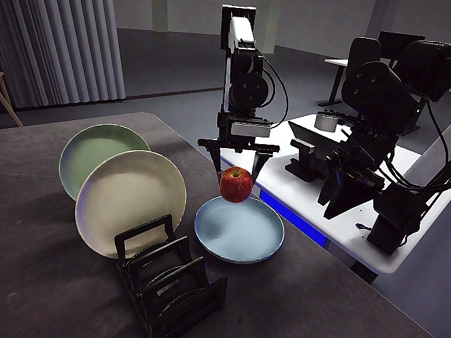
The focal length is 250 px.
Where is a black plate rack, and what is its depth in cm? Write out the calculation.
Pixel: (177, 293)
Opposite edges: (150, 221), (195, 326)
Span in pixels = sqrt((195 - 150)^2 + (326 - 221)^2) = 114 px
Physical span ≈ 18.5 cm
Depth = focal length * physical span / span in pixels = 250 * 18.5 / 114 = 40.6 cm
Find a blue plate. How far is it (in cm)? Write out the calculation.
Pixel: (243, 238)
Opposite edges: (194, 229), (284, 231)
Span in pixels = sqrt((284 - 194)^2 + (231 - 229)^2) = 90 px
Physical span ≈ 19.3 cm
Depth = focal length * physical span / span in pixels = 250 * 19.3 / 90 = 53.6 cm
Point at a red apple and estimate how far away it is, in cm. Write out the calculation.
Pixel: (237, 181)
Opposite edges: (232, 202), (240, 167)
Span in pixels = sqrt((240 - 232)^2 + (202 - 167)^2) = 36 px
Physical span ≈ 7.4 cm
Depth = focal length * physical span / span in pixels = 250 * 7.4 / 36 = 51.4 cm
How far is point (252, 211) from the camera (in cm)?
62.3
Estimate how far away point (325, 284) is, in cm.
47.4
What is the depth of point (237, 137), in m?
0.49
